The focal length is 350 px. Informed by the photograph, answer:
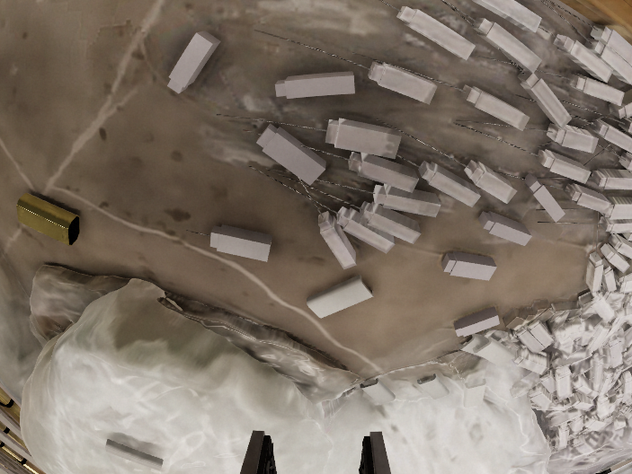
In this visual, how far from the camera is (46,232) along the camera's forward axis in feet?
0.481

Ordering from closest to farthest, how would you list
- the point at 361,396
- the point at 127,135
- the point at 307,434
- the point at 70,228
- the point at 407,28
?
the point at 407,28 < the point at 127,135 < the point at 70,228 < the point at 307,434 < the point at 361,396

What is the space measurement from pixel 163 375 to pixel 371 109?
14.5cm

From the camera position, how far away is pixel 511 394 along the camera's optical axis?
198 millimetres

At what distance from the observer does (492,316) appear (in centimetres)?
17.6

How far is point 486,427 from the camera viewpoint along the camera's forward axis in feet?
0.699

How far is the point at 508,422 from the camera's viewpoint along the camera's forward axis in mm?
199

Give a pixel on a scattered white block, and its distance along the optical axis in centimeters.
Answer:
[438, 175], 12.5 centimeters

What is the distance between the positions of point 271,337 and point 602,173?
0.629 feet

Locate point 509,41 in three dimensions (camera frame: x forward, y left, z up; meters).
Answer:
(0.092, -0.064, 0.066)

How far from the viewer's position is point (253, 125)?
127mm

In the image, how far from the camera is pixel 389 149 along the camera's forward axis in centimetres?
12.2

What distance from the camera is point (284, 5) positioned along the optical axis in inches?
3.93

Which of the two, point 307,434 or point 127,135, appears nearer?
point 127,135

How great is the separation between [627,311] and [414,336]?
0.149m

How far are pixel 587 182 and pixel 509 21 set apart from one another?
87 millimetres

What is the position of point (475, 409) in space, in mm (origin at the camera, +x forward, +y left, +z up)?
(220, -118, -129)

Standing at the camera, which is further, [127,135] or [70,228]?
[70,228]

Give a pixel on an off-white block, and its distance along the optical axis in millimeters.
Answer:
(336, 302), 174 millimeters

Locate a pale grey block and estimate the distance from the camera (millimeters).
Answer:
(343, 79), 106 millimeters
